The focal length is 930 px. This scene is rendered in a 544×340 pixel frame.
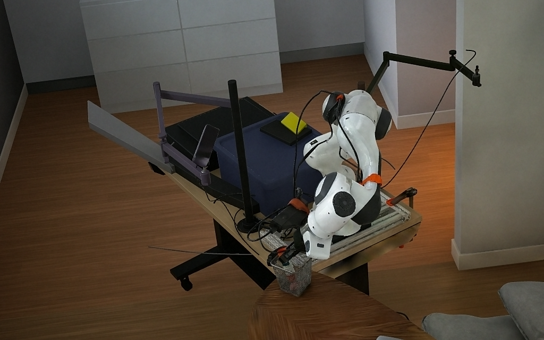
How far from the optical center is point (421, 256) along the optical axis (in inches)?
177.27

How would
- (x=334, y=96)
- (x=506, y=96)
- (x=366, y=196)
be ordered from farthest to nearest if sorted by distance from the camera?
(x=506, y=96), (x=334, y=96), (x=366, y=196)

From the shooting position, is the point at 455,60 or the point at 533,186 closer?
the point at 455,60

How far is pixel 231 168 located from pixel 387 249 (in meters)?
0.694

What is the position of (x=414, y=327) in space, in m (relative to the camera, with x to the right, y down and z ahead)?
(0.396, 0.437, 2.592)

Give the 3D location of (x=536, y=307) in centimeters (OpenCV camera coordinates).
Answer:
(82.8, 43.1, 292.0)

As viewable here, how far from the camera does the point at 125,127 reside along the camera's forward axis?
13.704ft

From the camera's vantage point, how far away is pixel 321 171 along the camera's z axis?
10.511 ft

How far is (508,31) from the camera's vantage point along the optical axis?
3793 mm

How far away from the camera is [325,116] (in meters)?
2.872

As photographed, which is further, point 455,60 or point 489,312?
point 489,312

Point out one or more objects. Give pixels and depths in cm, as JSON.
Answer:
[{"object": "mesh container", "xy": [282, 283], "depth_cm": 279.6}]

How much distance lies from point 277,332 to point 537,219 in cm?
204.8

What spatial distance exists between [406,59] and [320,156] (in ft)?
2.504

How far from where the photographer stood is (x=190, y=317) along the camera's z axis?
4274 millimetres

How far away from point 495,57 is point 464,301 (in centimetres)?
111.1

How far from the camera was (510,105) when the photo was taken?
13.021 ft

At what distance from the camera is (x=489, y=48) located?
12.547 ft
